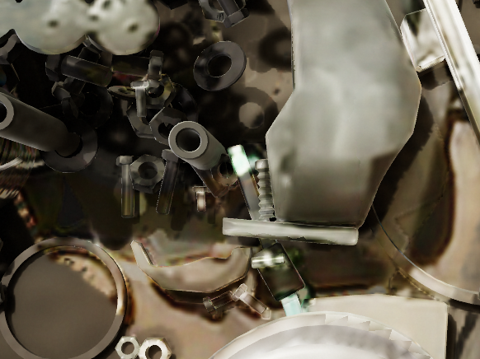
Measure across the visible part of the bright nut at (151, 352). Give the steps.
True size ≈ 1.2 cm
Opposite edges: (137, 352), (172, 352)
Size in the image = 172 - 137 = 35 px
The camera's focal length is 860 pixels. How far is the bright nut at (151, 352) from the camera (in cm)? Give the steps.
Depth = focal length × true size / size in the image = 860 × 1.2 / 35 = 29.5 cm
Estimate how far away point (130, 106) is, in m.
0.300
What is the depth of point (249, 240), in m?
0.304
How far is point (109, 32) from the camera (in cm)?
25.2
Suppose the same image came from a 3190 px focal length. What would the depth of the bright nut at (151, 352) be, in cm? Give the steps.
Depth = focal length × true size / size in the image = 3190 × 1.2 / 35 = 109.4 cm
